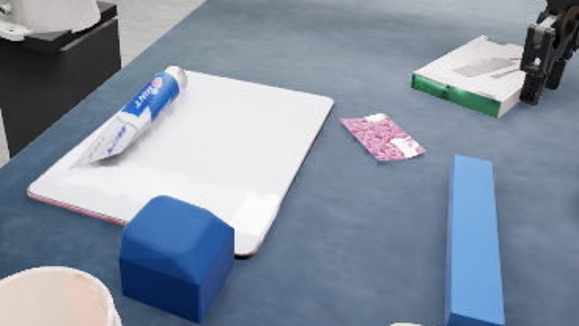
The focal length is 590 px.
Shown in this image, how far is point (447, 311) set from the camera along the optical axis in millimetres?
438

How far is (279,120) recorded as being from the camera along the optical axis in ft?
2.155

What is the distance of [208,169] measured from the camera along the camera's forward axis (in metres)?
0.569

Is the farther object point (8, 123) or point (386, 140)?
point (8, 123)

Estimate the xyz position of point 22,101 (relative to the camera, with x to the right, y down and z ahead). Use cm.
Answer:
(-41.1, -9.4, 87.2)

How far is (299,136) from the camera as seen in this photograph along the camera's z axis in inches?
24.87

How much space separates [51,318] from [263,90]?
439 mm

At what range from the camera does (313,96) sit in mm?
709

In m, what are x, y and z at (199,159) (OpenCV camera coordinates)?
(-0.090, -0.004, 0.581)

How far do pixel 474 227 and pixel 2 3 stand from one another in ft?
2.260

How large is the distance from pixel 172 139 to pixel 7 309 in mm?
321

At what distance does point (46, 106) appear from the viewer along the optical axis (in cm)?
86.2

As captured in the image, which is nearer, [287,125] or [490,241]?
[490,241]

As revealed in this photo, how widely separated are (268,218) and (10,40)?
52.0 centimetres

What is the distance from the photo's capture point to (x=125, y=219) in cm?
49.9

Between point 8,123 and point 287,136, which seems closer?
point 287,136

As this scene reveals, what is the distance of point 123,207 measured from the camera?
512mm
